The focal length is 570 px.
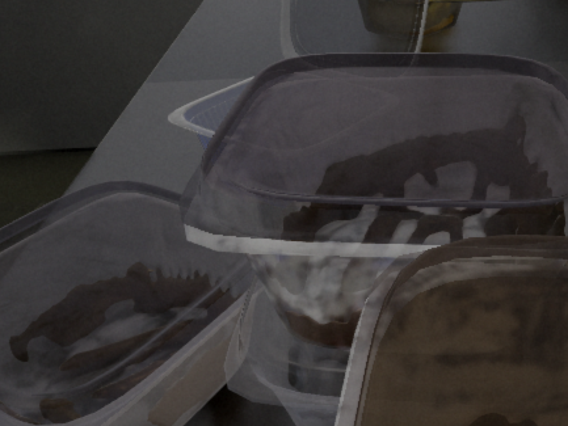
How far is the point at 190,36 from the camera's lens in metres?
0.753

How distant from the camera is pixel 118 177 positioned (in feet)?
1.437

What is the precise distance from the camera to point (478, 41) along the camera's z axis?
2.102ft

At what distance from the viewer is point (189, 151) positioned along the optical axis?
465 millimetres

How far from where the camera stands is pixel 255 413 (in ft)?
0.768

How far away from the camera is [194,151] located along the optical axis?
1.524ft

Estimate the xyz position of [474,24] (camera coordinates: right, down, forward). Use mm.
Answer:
(229, -217, 697)

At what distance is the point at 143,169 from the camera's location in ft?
1.461

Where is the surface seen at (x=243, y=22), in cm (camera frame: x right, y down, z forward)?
(-4.6, -23.6, 78.7)

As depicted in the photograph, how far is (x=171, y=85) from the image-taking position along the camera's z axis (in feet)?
1.973

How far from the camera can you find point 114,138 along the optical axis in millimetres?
501
